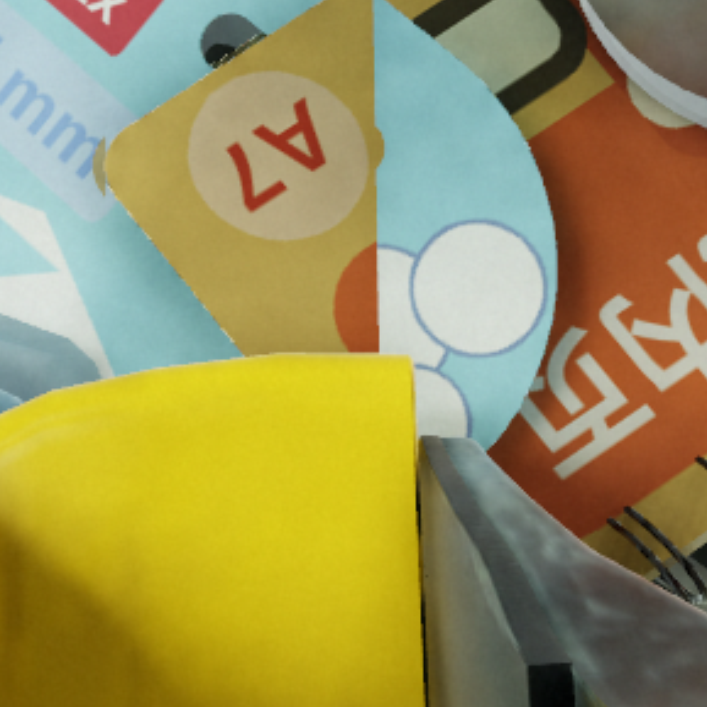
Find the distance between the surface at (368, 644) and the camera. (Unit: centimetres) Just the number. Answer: 13.6
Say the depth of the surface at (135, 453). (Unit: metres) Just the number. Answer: 0.139
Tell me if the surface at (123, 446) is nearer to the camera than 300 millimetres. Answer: yes
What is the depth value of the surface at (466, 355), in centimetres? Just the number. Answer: 17.9
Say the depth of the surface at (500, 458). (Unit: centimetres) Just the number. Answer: 18.0
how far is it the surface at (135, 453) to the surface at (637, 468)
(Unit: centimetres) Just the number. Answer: 6.5
